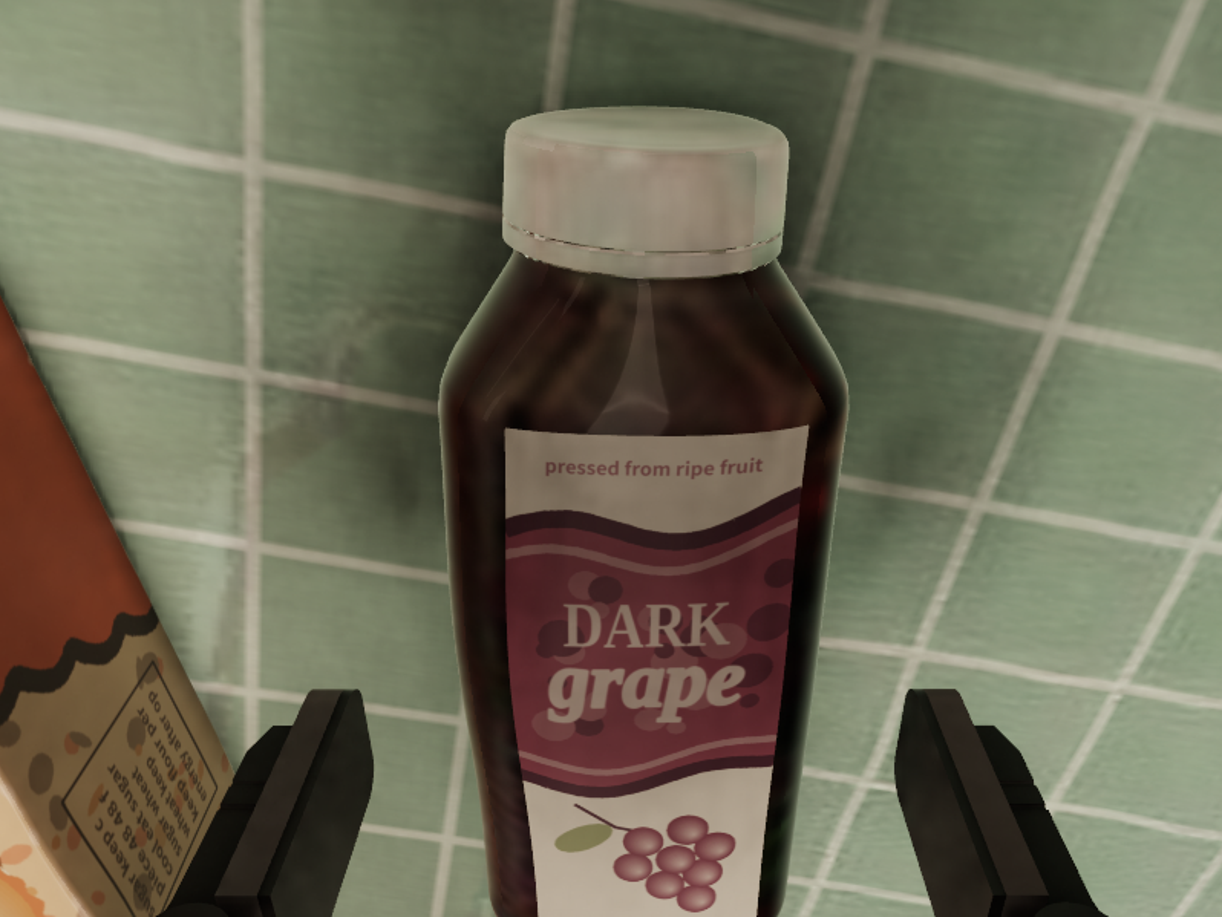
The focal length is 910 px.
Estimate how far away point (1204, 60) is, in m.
0.14
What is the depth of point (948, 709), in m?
0.13
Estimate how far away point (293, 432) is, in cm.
17.3
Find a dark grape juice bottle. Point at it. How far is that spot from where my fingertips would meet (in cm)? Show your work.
Where the fingertips would meet: at (634, 703), depth ≈ 15.0 cm
Dark grape juice bottle: at (669, 481), depth ≈ 13.0 cm
Ahead = object depth - fingertip depth = 13.0 - 15.0 = -2.0 cm
Right of the fingertips ≈ 0.5 cm
Down from the fingertips ≈ -3.8 cm
Straight-line distance = √(ahead² + right² + down²) = √((-2.0)² + 0.5² + (-3.8)²) = 4.3 cm
